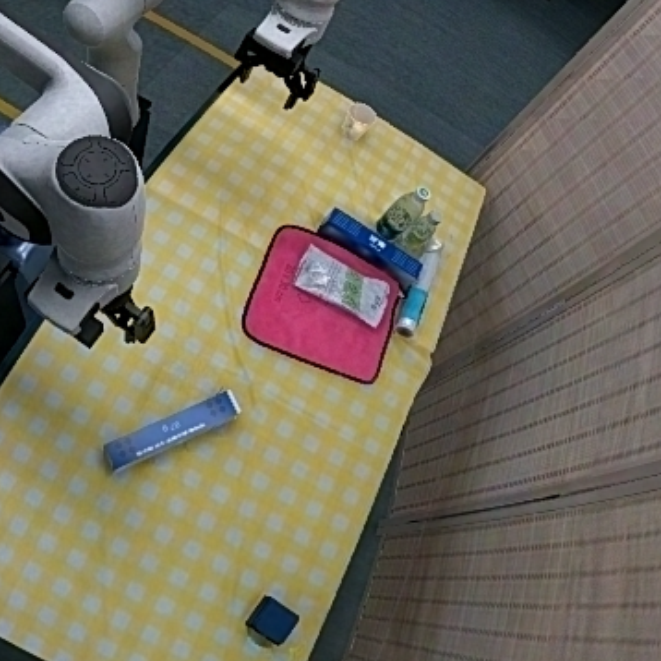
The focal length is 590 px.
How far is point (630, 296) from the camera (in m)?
1.086
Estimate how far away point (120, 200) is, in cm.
45.0
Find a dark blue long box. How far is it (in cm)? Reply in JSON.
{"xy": [340, 222], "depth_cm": 123.9}
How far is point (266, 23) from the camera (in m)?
0.762
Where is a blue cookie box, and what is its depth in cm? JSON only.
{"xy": [211, 412], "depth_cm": 100.9}
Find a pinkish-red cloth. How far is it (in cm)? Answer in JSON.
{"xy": [272, 314], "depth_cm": 115.7}
